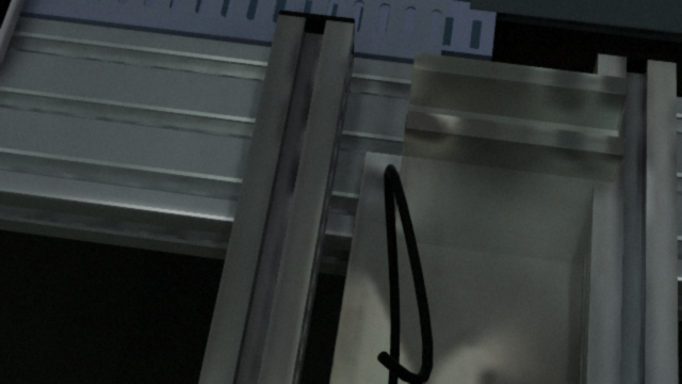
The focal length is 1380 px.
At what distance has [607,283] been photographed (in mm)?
479

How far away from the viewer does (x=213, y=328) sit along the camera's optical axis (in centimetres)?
46.5

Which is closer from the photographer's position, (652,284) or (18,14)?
(652,284)

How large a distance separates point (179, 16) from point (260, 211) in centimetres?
12.7

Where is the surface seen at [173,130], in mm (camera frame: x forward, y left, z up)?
(551, 67, 25)

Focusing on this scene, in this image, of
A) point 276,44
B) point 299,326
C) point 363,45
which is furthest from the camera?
point 363,45

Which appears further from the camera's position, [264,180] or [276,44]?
[276,44]

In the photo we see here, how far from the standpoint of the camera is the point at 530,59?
2.110 ft

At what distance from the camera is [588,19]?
0.58 metres

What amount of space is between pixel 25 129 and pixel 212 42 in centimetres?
8.6

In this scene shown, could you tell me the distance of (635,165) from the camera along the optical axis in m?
0.52

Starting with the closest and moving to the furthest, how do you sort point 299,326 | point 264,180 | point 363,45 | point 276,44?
1. point 299,326
2. point 264,180
3. point 276,44
4. point 363,45

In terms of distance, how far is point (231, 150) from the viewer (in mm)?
546

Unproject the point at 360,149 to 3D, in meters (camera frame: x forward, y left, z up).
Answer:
(0.558, -0.008, 0.017)

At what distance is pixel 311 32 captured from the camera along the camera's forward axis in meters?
0.55

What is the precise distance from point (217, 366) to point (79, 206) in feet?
0.36

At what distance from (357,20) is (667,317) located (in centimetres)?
19.2

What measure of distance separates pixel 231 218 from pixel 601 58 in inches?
6.17

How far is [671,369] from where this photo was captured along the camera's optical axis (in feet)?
1.51

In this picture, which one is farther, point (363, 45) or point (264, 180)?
point (363, 45)

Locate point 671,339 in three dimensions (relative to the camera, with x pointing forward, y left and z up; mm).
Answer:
(467, -112, -50)

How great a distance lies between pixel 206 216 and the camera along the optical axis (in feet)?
1.73
